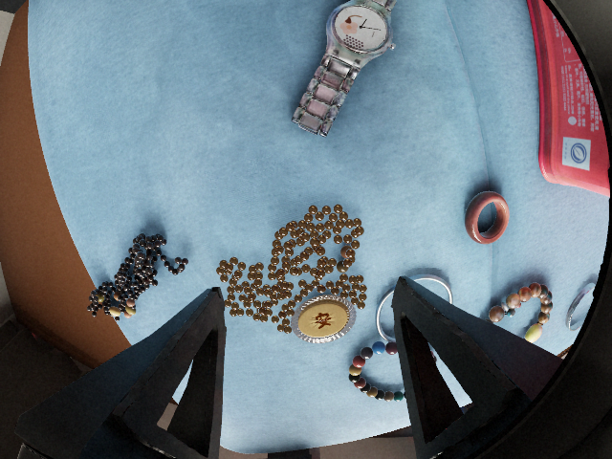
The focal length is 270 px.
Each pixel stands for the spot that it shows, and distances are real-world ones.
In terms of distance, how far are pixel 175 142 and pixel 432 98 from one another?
12.6 cm

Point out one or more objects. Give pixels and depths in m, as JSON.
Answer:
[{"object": "brown large bead bracelet", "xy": [536, 333], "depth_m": 0.151}, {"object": "reddish-brown ring", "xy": [500, 205], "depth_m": 0.122}, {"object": "silver wristwatch", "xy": [347, 45], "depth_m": 0.098}, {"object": "multicolour bead bracelet", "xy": [386, 397], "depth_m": 0.167}, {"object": "black bead necklace", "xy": [145, 278], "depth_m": 0.128}, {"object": "thin bangle", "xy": [381, 333], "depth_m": 0.150}]

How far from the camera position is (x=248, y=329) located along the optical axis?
152mm

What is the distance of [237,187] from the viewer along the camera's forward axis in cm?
12.6

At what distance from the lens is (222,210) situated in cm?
12.9

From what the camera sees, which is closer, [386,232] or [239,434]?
[386,232]

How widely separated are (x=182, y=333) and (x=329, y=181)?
0.09m

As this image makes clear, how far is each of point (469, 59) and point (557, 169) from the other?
8.0cm

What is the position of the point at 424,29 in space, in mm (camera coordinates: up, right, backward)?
(99, 58, -101)

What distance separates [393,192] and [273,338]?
0.351ft

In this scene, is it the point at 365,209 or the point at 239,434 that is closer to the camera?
the point at 365,209

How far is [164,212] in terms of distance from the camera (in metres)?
0.13

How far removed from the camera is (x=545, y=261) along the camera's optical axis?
0.472 ft

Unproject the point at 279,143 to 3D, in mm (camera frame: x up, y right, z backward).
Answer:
(39, -12, -120)

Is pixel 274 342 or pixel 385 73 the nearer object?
pixel 385 73

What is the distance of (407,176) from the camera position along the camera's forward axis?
0.12 metres

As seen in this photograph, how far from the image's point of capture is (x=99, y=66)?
3.96 inches

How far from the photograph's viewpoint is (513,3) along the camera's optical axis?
90 millimetres
